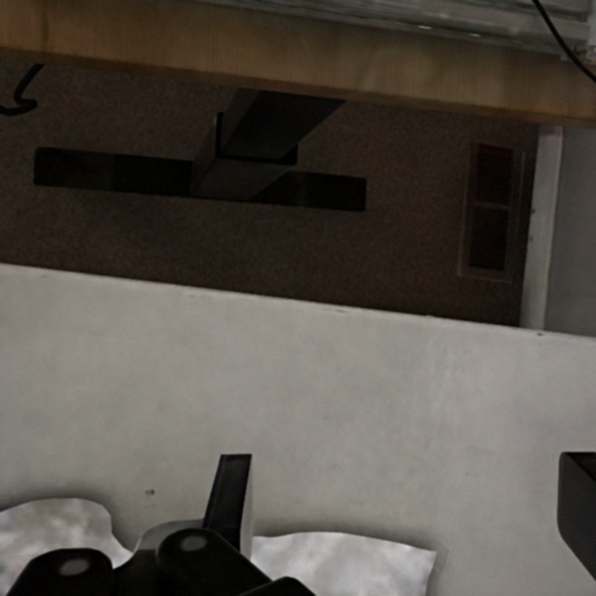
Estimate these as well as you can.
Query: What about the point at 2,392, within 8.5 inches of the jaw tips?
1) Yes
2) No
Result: 1
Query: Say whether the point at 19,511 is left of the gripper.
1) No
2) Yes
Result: 2
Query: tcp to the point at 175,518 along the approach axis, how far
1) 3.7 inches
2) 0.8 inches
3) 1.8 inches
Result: 1
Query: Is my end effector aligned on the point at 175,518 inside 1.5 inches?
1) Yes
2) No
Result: 2
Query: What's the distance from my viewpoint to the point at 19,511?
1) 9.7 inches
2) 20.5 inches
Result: 1
